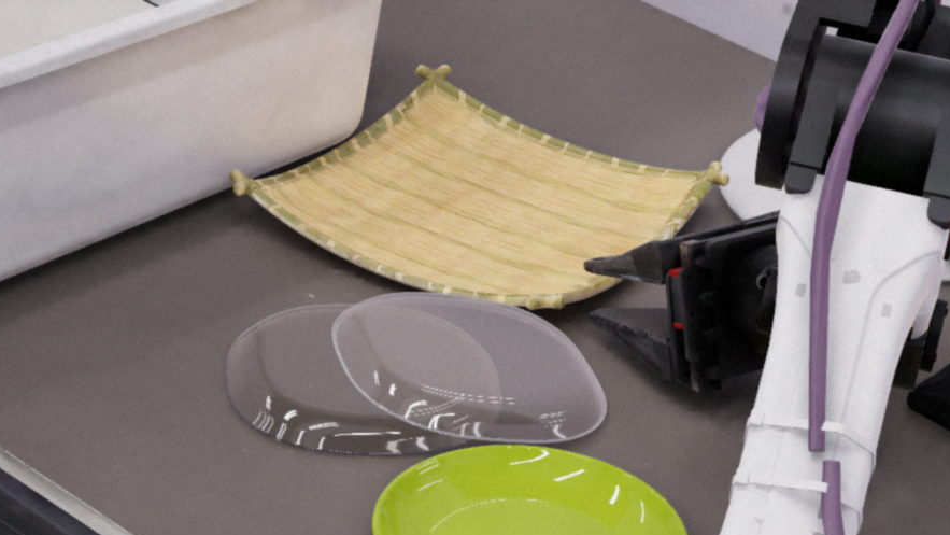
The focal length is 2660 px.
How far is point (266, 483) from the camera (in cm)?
132.1
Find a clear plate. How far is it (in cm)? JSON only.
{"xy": [485, 371], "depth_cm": 138.5}
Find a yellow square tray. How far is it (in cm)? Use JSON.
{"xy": [473, 227], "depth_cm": 155.7}
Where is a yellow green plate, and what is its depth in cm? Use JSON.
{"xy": [606, 525], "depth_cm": 131.7}
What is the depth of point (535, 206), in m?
1.589
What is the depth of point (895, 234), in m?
0.990
